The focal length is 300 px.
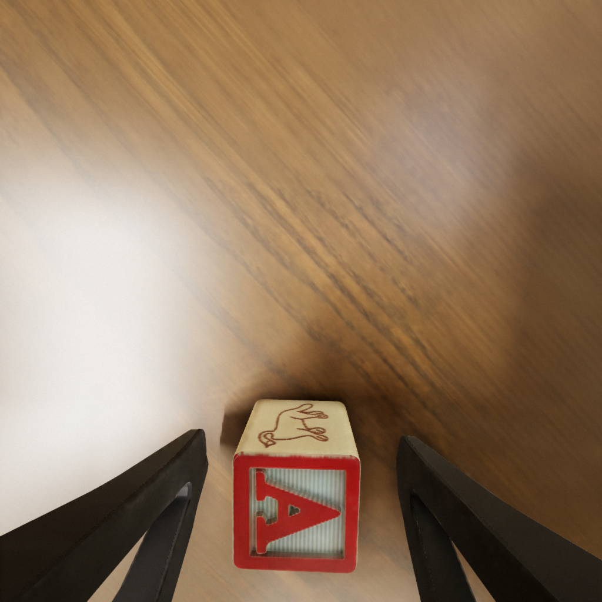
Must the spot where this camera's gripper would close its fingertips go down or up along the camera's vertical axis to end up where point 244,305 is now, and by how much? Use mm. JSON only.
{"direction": "up", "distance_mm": 44}

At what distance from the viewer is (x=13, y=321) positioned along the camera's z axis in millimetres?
98

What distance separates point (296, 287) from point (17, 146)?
0.10 meters

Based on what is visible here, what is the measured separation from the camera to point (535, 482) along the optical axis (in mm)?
99

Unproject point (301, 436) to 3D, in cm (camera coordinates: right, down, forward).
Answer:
(0.0, 3.5, 7.7)

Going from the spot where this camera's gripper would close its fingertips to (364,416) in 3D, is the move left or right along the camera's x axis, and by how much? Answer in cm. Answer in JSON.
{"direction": "right", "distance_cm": 2.1}

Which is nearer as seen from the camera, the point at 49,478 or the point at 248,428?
the point at 248,428

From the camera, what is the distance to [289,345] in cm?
9.7

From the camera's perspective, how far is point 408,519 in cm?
7.8

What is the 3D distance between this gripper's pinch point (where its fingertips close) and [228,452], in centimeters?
2.7

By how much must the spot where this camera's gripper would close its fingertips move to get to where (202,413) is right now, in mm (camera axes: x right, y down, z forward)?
(-33, -8, 9)

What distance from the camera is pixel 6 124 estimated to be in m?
0.09

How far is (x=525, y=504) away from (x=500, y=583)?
0.08m

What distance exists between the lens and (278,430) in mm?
79

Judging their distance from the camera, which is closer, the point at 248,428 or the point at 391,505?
the point at 248,428

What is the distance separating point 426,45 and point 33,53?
11.7cm

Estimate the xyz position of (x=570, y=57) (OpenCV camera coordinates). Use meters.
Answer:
(0.078, -0.070, 0.087)

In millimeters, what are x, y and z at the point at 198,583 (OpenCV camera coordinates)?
(-36, 100, 106)

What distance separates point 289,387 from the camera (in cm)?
9.8

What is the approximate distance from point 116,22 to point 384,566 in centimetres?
19.4

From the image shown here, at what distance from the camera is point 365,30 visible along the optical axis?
0.09 meters

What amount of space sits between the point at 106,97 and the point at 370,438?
0.445ft

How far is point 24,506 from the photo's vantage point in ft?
0.34

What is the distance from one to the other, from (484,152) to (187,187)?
0.09 m
